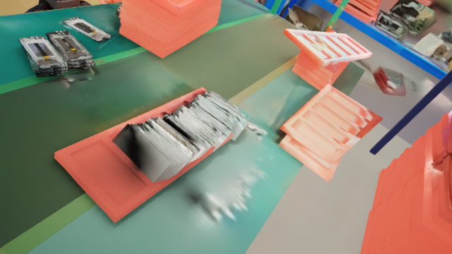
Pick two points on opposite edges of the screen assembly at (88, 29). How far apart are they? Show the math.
Actual size ≈ 16.0 cm
Endpoints: (69, 19), (106, 40)
Size in pixels = √((106 − 69)² + (40 − 19)²) = 43 px
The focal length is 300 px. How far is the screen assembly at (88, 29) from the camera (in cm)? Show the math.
Distance = focal length × actual size / size in pixels = 300 × 16.0 / 43 = 111.6 cm
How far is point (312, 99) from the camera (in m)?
1.266
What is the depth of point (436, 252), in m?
1.464
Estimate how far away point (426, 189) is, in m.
1.638
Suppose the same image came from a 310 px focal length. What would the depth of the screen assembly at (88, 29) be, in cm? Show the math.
Distance = focal length × actual size / size in pixels = 310 × 16.0 / 43 = 115.3 cm
